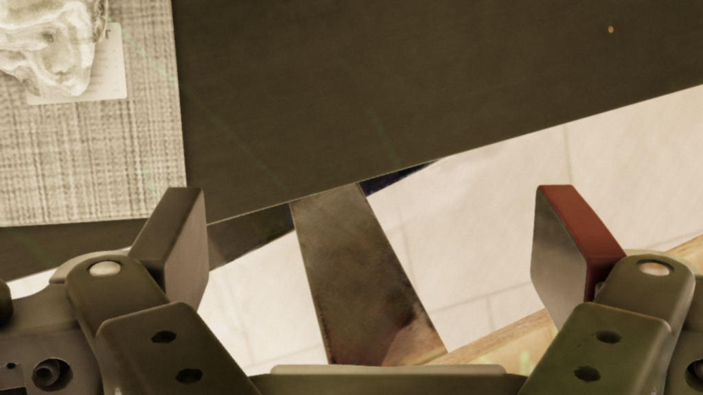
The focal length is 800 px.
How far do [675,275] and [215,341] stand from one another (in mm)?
68

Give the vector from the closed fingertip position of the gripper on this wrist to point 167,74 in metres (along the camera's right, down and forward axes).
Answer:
(-0.115, -0.079, 0.307)

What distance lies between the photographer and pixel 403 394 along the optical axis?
94 millimetres

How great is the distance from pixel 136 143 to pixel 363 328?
12.38 inches

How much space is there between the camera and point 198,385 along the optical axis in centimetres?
8.5

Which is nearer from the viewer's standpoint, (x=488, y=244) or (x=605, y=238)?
(x=605, y=238)

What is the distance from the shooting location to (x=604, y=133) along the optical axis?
1.354 meters

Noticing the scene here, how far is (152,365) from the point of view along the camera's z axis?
8.9cm

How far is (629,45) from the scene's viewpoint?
523 millimetres

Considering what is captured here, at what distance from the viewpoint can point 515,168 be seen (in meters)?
1.348

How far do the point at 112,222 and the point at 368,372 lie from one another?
43.5cm

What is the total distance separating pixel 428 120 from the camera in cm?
51.7

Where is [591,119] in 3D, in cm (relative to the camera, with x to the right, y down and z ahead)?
(40.4, -13.1, 134.2)

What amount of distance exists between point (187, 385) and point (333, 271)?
769 millimetres

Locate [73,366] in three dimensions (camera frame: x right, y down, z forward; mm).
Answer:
(-41, 25, 118)

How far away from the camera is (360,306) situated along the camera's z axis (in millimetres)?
763

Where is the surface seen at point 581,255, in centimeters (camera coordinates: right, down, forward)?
(3.8, 1.0, 13.3)

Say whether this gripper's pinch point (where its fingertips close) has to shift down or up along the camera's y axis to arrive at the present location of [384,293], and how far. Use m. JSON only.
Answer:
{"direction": "down", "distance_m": 0.088}

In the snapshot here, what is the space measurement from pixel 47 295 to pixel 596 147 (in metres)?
1.324

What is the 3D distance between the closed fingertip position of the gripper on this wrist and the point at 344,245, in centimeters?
72.9

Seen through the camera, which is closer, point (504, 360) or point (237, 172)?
point (237, 172)

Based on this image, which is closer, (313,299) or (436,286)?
(313,299)

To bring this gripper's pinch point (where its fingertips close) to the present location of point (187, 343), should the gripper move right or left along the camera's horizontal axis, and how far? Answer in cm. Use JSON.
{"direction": "left", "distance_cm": 2.3}

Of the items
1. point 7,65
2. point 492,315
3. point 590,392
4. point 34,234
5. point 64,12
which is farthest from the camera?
point 492,315

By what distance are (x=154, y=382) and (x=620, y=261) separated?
0.240ft

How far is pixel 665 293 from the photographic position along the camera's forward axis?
11.2cm

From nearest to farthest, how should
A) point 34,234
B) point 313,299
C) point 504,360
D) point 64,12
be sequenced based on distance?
point 64,12 < point 34,234 < point 504,360 < point 313,299
